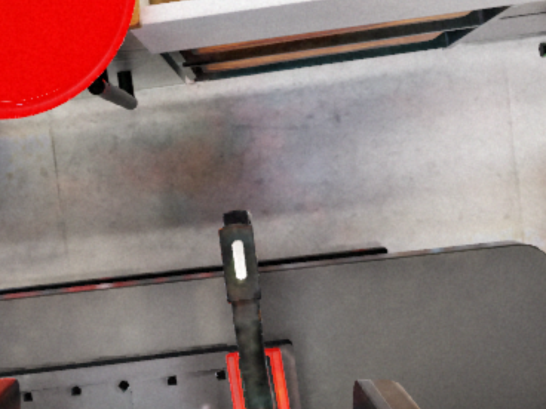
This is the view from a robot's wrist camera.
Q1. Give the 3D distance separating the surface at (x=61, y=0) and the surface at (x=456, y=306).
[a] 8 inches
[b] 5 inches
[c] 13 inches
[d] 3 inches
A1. [c]

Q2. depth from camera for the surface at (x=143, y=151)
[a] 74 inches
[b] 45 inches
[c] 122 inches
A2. [b]

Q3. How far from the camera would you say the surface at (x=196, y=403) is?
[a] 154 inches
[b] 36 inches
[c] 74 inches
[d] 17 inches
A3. [d]

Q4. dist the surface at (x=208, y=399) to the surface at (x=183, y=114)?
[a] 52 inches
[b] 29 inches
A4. [b]

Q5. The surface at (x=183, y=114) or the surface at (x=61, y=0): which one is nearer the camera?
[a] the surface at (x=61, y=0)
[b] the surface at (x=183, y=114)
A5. [a]

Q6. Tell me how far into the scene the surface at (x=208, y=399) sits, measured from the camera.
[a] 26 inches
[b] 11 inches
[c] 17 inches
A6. [c]

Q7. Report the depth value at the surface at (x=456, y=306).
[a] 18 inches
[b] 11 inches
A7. [a]

